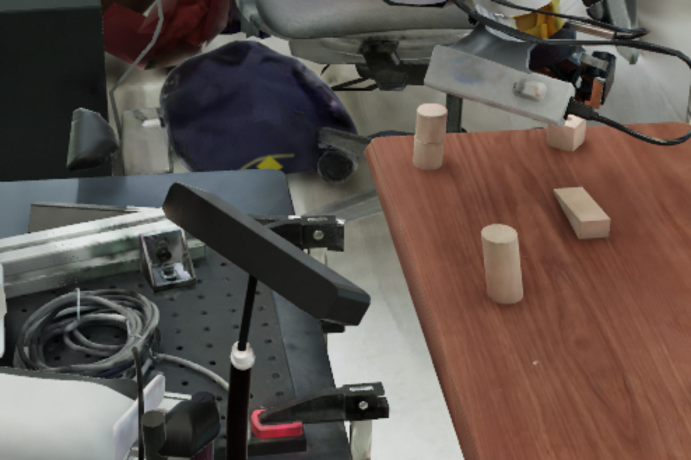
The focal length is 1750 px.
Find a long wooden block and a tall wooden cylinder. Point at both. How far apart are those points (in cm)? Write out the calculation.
Long wooden block: pixel (596, 223), depth ≈ 161.5 cm
Tall wooden cylinder: pixel (504, 257), depth ≈ 150.2 cm
Offset across the image ≈ 9.5 cm
Depth offset = 161.5 − 150.2 = 11.3 cm
Total distance = √(offset across the image² + depth offset²) = √(9.5² + 11.3²) = 14.8 cm
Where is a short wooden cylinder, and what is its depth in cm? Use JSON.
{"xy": [424, 153], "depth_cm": 170.7}
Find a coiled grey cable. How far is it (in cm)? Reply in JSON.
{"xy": [31, 355], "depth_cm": 143.8}
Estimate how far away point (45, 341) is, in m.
1.472
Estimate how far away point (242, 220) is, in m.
1.124
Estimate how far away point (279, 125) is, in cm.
316.3
